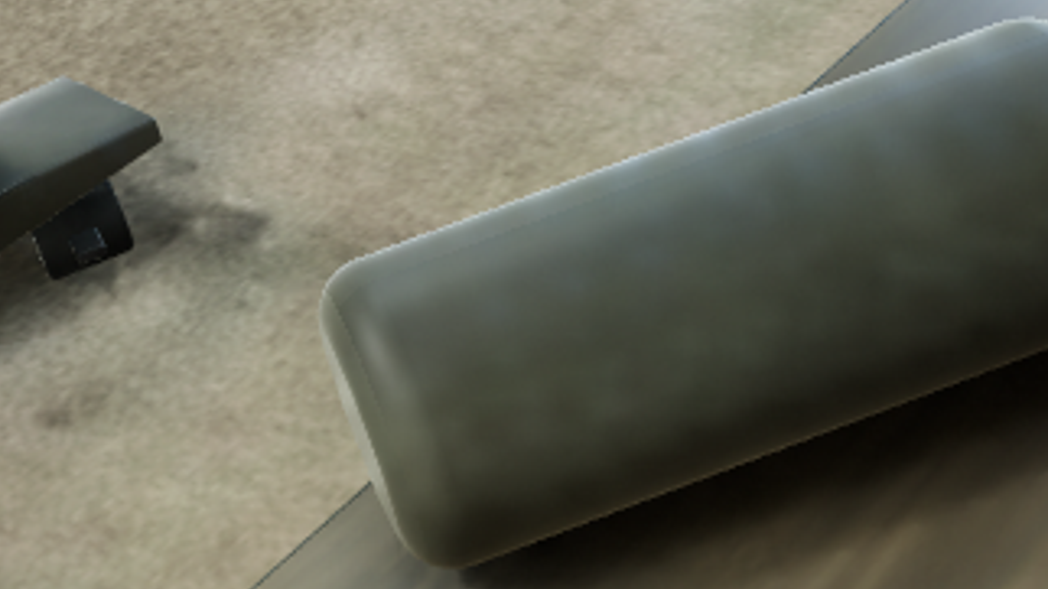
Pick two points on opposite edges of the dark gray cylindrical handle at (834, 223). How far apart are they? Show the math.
Real span ≈ 2.7 cm
Endpoints: (788, 101), (901, 402)
Span in the image = √((901 − 788)² + (402 − 101)²) = 322 px
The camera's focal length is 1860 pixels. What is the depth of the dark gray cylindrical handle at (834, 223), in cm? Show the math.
Distance = focal length × real span ÷ span in the image = 1860 × 2.7 ÷ 322 = 15.6 cm
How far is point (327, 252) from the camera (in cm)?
81.3
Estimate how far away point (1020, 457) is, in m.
0.158
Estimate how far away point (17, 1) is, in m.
1.066
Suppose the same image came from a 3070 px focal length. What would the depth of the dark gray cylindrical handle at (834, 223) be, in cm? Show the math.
Distance = focal length × real span ÷ span in the image = 3070 × 2.7 ÷ 322 = 25.7 cm
